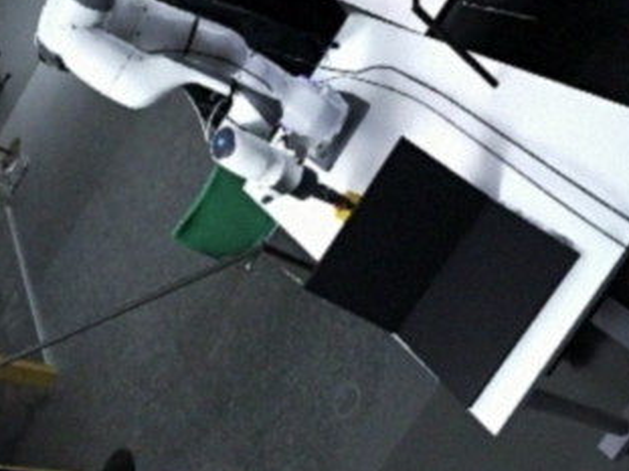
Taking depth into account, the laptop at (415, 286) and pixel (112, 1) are 2.7 ft apart.
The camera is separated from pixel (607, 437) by 5.1 ft.
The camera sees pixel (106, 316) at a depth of 4.4 ft.
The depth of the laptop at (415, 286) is 4.2 ft.
